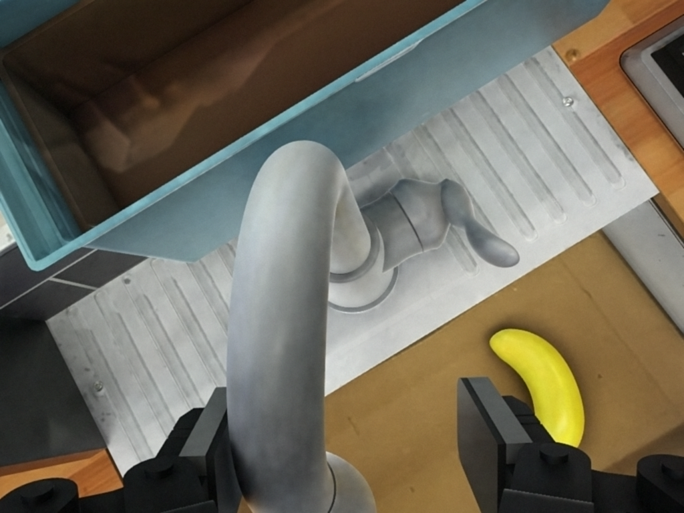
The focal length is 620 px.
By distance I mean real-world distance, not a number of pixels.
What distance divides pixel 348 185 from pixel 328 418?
28.8cm

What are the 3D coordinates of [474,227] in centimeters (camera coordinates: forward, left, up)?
(25.5, -5.5, 1.2)

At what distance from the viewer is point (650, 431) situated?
38.5cm

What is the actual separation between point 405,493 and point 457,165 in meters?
0.214

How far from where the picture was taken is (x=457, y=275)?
332 millimetres

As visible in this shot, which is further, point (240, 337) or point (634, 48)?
point (634, 48)

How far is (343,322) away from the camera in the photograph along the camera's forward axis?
333 millimetres

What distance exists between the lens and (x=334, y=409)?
0.428 metres

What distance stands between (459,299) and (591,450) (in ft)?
0.487

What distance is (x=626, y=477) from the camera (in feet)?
0.357

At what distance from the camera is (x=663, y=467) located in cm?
10.0

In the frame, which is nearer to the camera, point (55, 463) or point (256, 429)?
point (256, 429)

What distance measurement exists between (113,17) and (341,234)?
0.395 feet

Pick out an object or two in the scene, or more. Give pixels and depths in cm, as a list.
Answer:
- yellow banana (569, 423): 36.6 cm
- grey tap (270, 316): 11.5 cm

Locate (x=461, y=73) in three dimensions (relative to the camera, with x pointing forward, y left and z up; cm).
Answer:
(25.6, -4.9, 7.6)

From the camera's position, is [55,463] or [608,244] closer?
[55,463]

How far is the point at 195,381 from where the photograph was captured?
0.335 metres

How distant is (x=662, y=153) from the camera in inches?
13.01
